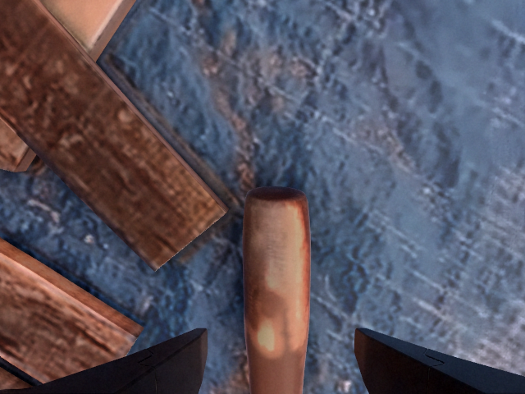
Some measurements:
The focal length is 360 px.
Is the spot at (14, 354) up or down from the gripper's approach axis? Move the gripper down.
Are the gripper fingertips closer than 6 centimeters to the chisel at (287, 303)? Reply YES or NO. YES
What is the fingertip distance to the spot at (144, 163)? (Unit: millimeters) roughly 99 millimeters
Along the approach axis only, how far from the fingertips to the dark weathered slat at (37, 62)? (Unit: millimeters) 44 millimeters ahead.
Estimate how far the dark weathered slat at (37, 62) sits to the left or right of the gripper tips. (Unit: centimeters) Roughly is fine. Probably 11 centimeters to the left.
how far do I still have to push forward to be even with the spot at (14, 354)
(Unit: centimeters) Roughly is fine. About 5 centimeters, forward only.
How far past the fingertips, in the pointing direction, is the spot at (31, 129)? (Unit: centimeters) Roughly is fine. 4 centimeters forward.
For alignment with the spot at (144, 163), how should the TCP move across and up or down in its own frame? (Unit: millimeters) It's 63 millimeters to the left and 64 millimeters up.
